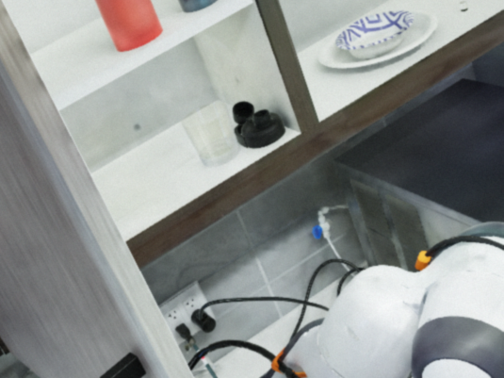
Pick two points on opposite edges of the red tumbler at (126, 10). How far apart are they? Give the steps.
Physical span ~ 7.5 cm
Edge pixels: (103, 20), (150, 0)
Span in pixels = sqrt((150 - 103)**2 + (20 - 0)**2) = 51 px
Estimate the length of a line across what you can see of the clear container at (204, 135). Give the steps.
Physical span ~ 7.4 cm
Edge pixels: (191, 142), (233, 128)
Span in pixels = sqrt((233 - 191)**2 + (142 - 128)**2) = 44 px
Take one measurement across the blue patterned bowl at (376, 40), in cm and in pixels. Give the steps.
Physical span ~ 13.4 cm
Edge pixels: (339, 47), (411, 23)
Span in pixels = sqrt((411 - 339)**2 + (47 - 23)**2) = 76 px
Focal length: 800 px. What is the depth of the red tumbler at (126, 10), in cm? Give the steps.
Depth = focal length * physical span / span in pixels = 800 * 7.5 / 51 = 117.6 cm
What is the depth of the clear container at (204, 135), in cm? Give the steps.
Depth = focal length * physical span / span in pixels = 800 * 7.4 / 44 = 134.5 cm
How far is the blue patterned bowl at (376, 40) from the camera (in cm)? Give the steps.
Depth = focal length * physical span / span in pixels = 800 * 13.4 / 76 = 141.1 cm
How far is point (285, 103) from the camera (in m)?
1.324
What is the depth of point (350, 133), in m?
1.379
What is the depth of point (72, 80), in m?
1.178
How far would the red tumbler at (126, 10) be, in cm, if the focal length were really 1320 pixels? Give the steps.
Depth = focal length * physical span / span in pixels = 1320 * 7.5 / 51 = 194.1 cm
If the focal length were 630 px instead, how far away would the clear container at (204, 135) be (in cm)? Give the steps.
Depth = focal length * physical span / span in pixels = 630 * 7.4 / 44 = 106.0 cm
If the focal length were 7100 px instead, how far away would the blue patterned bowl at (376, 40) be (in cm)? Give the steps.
Depth = focal length * physical span / span in pixels = 7100 * 13.4 / 76 = 1251.8 cm
